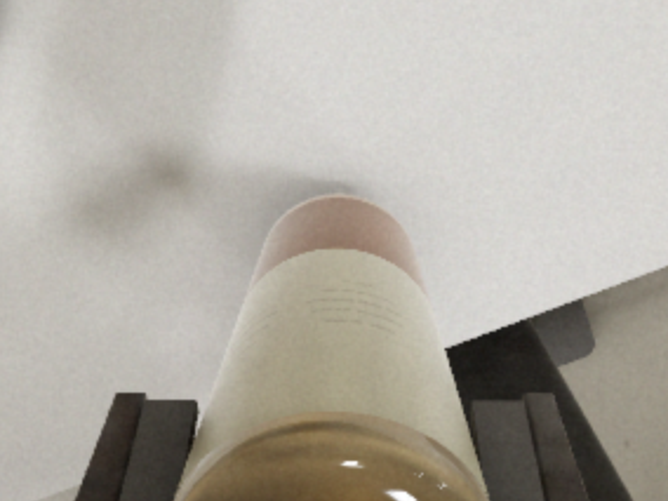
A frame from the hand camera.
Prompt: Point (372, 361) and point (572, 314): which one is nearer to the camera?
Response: point (372, 361)

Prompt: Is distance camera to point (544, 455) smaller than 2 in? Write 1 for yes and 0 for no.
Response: 0

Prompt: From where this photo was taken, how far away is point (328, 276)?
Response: 4.9 in

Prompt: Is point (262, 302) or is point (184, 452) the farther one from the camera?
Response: point (262, 302)

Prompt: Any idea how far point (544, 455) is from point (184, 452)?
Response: 1.9 in

